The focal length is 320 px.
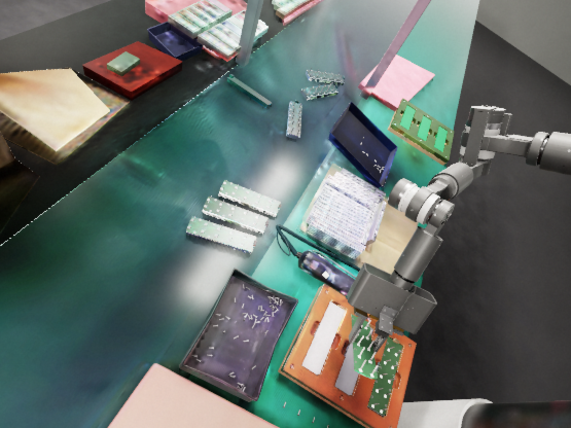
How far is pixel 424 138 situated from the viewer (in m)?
1.277

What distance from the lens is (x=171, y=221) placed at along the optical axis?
31.74 inches

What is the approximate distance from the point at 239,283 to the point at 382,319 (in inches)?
13.94

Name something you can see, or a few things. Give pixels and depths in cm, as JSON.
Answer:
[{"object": "circuit board", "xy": [327, 90], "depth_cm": 124.4}, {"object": "heatsink", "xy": [333, 240], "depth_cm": 87.9}, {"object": "dark screw tray", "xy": [237, 355], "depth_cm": 69.4}, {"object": "orange fixture tray", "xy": [364, 386], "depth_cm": 70.3}, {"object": "dark electric screwdriver", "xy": [326, 269], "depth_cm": 80.2}]

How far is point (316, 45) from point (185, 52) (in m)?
0.627

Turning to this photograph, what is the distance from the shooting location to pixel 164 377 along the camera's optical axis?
24.72 inches

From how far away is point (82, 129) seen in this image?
638mm

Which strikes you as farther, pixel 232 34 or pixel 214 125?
pixel 232 34

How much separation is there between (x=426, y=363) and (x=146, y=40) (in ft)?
6.198

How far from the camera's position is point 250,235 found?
0.827 metres

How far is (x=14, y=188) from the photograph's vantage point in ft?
2.417

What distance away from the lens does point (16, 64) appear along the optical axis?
0.901 metres

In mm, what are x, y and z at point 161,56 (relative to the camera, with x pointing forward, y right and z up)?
(1036, -383, 493)

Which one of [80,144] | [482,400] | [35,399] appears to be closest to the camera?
[35,399]

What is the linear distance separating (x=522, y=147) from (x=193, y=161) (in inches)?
32.03

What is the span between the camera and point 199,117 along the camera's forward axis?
1.001m

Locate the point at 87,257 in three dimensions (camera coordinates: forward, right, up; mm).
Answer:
(712, -409, -92)
